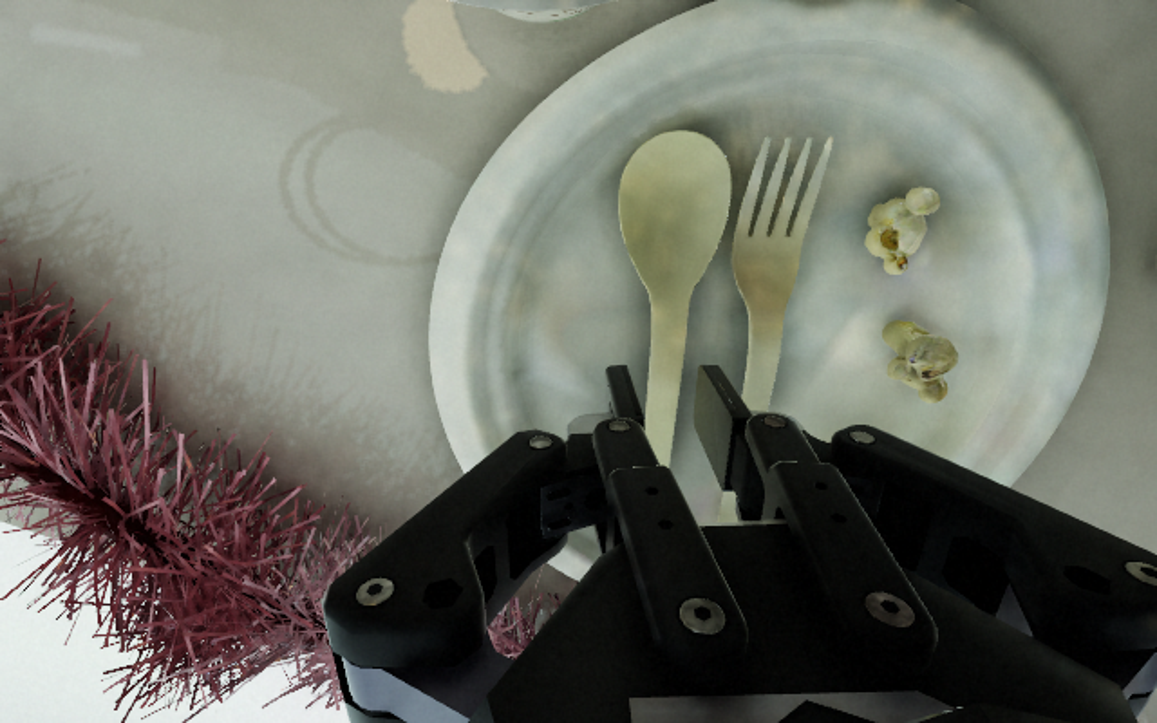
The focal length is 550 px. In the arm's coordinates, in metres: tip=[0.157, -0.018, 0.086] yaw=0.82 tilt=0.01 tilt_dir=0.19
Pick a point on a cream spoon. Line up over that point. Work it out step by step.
Cream spoon: pixel (677, 253)
Going straight down, the gripper lands at: (653, 370)
Gap right in the picture ≈ 0.008 m
Gap up in the picture ≈ 0.039 m
Picture right, in the arm's axes = (cos(yaw), sin(yaw)) = (cos(0.82), sin(0.82)) = (0.682, 0.731)
Picture up, in the arm's axes = (-sin(yaw), cos(yaw)) = (-0.731, 0.682)
Move = gap right × picture right + gap up × picture up = 0.008 × (0.682, 0.731) + 0.039 × (-0.731, 0.682) = (-0.023, 0.032) m
Goal = tip + move = (0.157, -0.018) + (-0.023, 0.032) = (0.134, 0.014) m
Distance to move = √((-0.023)² + 0.032²) = 0.039 m
Lined up already (within 0.02 m)? 0.039 ≥ 0.02, so no
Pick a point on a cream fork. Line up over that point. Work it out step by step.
Cream fork: pixel (772, 268)
Going straight down, the gripper lands at: (653, 370)
Gap right in the picture ≈ 0.041 m
Gap up in the picture ≈ 0.033 m
Picture right, in the arm's axes = (cos(yaw), sin(yaw)) = (cos(0.82), sin(0.82)) = (0.682, 0.731)
Picture up, in the arm's axes = (-sin(yaw), cos(yaw)) = (-0.731, 0.682)
Move = gap right × picture right + gap up × picture up = 0.041 × (0.682, 0.731) + 0.033 × (-0.731, 0.682) = (0.004, 0.052) m
Goal = tip + move = (0.157, -0.018) + (0.004, 0.052) = (0.161, 0.034) m
Distance to move = √(0.004² + 0.052²) = 0.052 m
Lined up already (within 0.02 m)? 0.052 ≥ 0.02, so no
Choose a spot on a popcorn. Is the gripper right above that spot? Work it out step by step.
Popcorn: pixel (884, 239)
Going straight down, the gripper lands at: (653, 370)
Gap right in the picture ≈ 0.073 m
Gap up in the picture ≈ 0.043 m
Picture right, in the arm's axes = (cos(yaw), sin(yaw)) = (cos(0.82), sin(0.82)) = (0.682, 0.731)
Picture up, in the arm's axes = (-sin(yaw), cos(yaw)) = (-0.731, 0.682)
Move = gap right × picture right + gap up × picture up = 0.073 × (0.682, 0.731) + 0.043 × (-0.731, 0.682) = (0.018, 0.083) m
Goal = tip + move = (0.157, -0.018) + (0.018, 0.083) = (0.175, 0.065) m
Distance to move = √(0.018² + 0.083²) = 0.085 m
Lined up (within 0.02 m)? 0.085 ≥ 0.02, so no
